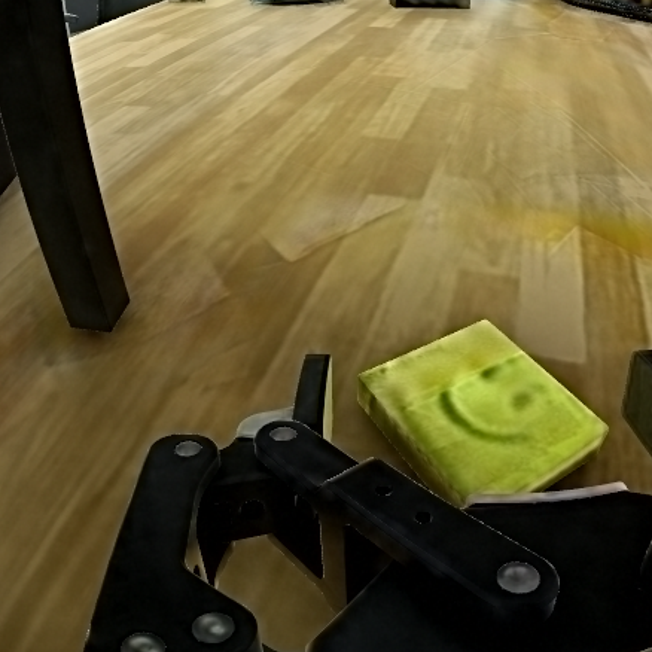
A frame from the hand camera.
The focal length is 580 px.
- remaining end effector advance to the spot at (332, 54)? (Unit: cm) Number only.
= 40.3
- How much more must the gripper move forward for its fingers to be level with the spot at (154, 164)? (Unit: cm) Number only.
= 17.9
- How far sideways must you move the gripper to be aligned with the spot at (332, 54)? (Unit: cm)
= left: 6.5
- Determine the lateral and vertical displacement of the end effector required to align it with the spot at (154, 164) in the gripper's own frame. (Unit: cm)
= left: 16.1, then up: 4.1
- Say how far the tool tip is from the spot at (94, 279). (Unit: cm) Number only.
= 13.6
